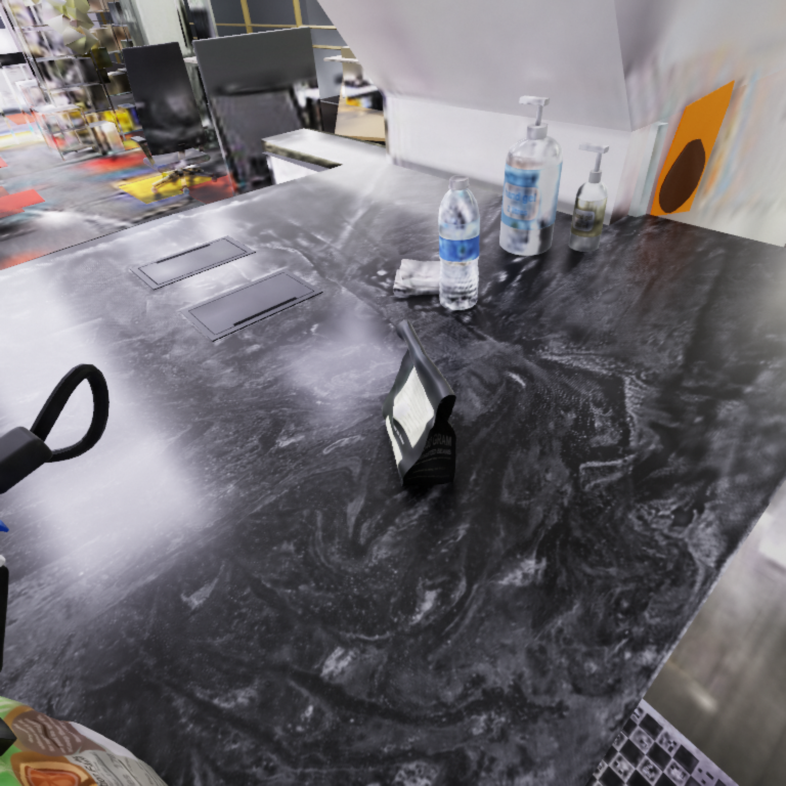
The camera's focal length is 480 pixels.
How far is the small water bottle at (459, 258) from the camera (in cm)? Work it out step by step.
Real span ≈ 18.9 cm
Opposite edges: (459, 190), (459, 310)
Span in pixels = 310 − 190 = 120 px
Depth = focal length × real span ÷ span in pixels = 480 × 18.9 ÷ 120 = 75.6 cm
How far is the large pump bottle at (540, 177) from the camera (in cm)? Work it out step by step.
Real span ≈ 10.1 cm
Opposite edges: (504, 172), (560, 180)
Span in pixels = √((560 − 504)² + (180 − 172)²) = 57 px
Depth = focal length × real span ÷ span in pixels = 480 × 10.1 ÷ 57 = 85.1 cm
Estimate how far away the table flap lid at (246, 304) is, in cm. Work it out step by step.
Real span ≈ 19.6 cm
Opposite edges: (201, 323), (299, 283)
Span in pixels = √((299 − 201)² + (323 − 283)²) = 106 px
Depth = focal length × real span ÷ span in pixels = 480 × 19.6 ÷ 106 = 88.8 cm
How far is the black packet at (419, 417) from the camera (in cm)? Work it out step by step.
Real span ≈ 16.3 cm
Opposite edges: (419, 339), (419, 484)
Span in pixels = 484 − 339 = 145 px
Depth = focal length × real span ÷ span in pixels = 480 × 16.3 ÷ 145 = 54.0 cm
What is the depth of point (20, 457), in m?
0.127
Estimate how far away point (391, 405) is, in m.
0.588
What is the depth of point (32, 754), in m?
0.259
